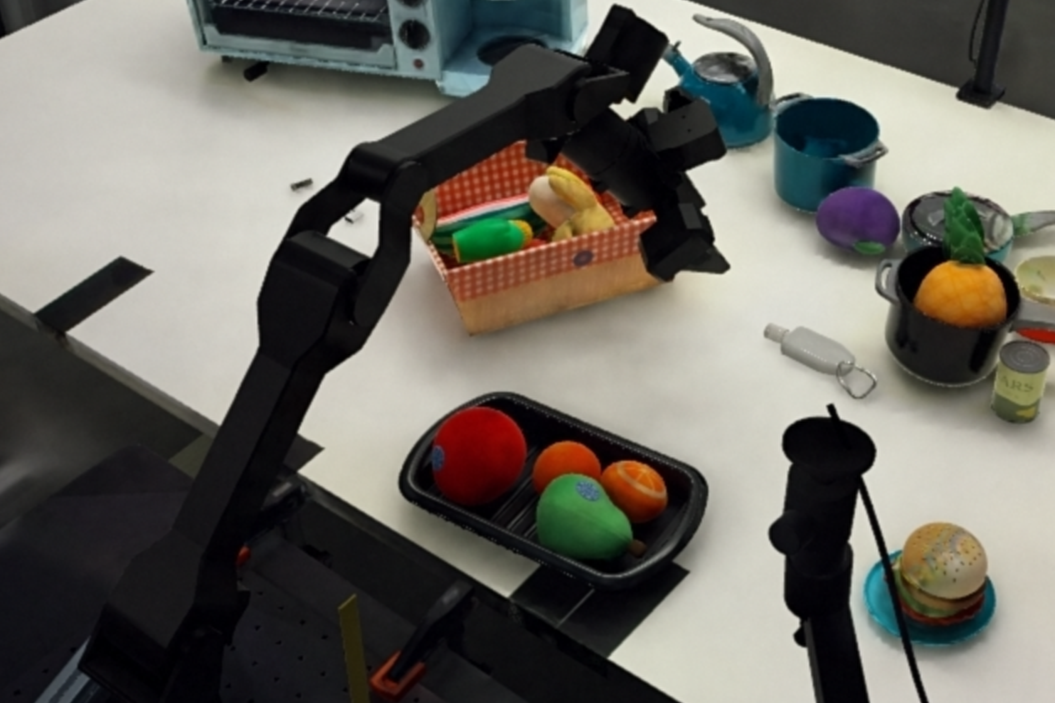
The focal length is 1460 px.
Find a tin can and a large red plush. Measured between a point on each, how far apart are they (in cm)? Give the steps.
Tin can: pixel (1032, 370), depth ≈ 126.5 cm
Large red plush: pixel (473, 465), depth ≈ 117.6 cm
Gap in the image plane ≈ 47.9 cm
Depth gap = 126.5 - 117.6 = 8.9 cm
Distance = √(gap in the image plane² + depth gap²) = √(47.9² + 8.9²) = 48.7 cm
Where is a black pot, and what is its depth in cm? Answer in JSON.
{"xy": [907, 338], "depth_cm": 131.4}
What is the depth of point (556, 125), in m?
1.13
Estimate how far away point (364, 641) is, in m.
1.18
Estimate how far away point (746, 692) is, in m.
1.08
